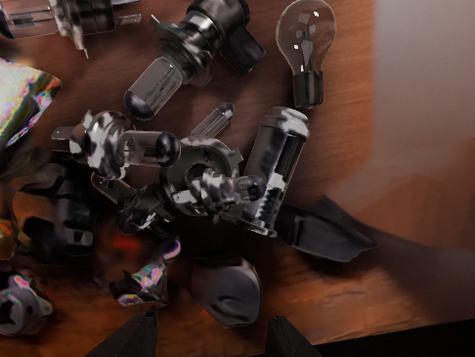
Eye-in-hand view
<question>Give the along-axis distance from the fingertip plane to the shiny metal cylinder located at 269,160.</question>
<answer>Around 0.085 m</answer>
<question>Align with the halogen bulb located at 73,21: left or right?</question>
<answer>Left</answer>
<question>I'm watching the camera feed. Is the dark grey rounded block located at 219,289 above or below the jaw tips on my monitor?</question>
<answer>Above</answer>
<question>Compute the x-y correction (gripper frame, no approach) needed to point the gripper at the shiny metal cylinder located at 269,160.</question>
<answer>Right 0.024 m, up 0.027 m</answer>
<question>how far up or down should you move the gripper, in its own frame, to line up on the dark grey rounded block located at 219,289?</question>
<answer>Down 0.040 m</answer>
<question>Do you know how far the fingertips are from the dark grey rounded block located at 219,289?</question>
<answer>Around 0.082 m</answer>
